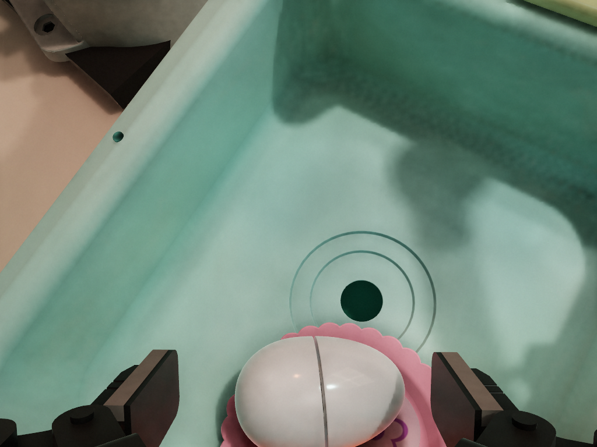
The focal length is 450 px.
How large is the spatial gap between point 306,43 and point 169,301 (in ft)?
0.432

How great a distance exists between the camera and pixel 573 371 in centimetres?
16.6

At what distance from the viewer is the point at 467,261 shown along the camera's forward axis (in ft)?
0.627

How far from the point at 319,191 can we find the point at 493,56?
88 mm

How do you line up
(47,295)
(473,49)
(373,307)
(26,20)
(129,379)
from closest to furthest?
(129,379)
(47,295)
(473,49)
(373,307)
(26,20)

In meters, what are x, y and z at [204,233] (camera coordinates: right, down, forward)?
(-0.043, 0.005, 0.203)

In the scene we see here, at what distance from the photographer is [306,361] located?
0.148m

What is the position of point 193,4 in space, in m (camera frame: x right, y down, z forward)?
(-0.063, -0.131, 0.268)

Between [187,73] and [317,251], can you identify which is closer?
[187,73]

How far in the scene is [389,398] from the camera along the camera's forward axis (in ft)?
0.488

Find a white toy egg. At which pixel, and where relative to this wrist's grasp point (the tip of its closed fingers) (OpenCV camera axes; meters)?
(339, 401), offset (0.011, 0.007, -0.006)

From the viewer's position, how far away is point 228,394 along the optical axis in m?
0.184

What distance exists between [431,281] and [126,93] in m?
0.215

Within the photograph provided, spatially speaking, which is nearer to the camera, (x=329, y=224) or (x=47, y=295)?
(x=47, y=295)

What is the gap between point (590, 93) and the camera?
15.8 cm

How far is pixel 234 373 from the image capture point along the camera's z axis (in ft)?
0.613

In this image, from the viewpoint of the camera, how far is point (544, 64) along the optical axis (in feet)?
0.519

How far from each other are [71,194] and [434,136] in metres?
0.154
